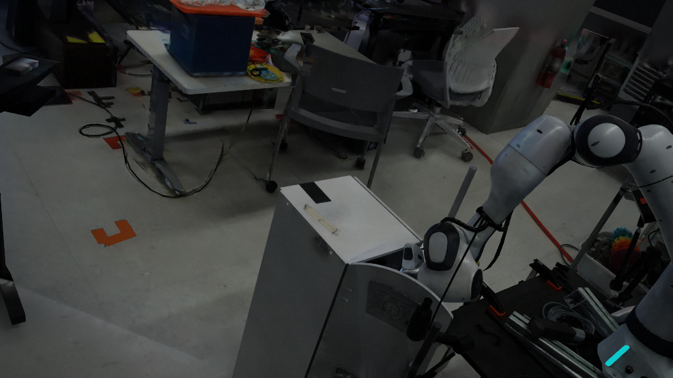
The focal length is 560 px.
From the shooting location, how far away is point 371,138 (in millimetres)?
2755

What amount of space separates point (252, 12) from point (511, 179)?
5.473 feet

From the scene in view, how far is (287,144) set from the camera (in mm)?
3238

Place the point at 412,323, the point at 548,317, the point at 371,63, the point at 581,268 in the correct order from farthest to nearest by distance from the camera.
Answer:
1. the point at 581,268
2. the point at 371,63
3. the point at 548,317
4. the point at 412,323

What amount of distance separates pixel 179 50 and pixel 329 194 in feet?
4.480

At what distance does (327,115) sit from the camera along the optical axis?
2828 millimetres

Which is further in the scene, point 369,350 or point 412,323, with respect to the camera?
point 369,350

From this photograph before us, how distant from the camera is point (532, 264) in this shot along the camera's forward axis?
165.8 centimetres

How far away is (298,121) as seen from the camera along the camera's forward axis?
2719mm

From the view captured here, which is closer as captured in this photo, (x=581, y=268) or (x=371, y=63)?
(x=371, y=63)

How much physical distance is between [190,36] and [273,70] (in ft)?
1.502

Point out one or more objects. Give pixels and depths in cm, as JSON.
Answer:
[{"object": "black handheld cylinder", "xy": [541, 330], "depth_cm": 131.8}, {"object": "yellow plate", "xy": [280, 75], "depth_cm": 268.2}, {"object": "gray coiled cable", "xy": [590, 328], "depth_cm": 144.8}]

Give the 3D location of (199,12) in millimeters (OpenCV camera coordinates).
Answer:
(-562, -724, 2317)

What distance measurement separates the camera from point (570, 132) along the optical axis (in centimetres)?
120.1

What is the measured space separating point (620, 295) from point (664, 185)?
61.9 cm

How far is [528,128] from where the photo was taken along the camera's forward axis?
1222 millimetres

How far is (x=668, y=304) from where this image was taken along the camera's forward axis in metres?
1.193

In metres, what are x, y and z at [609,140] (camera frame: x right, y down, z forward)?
(0.533, -0.095, 1.102)
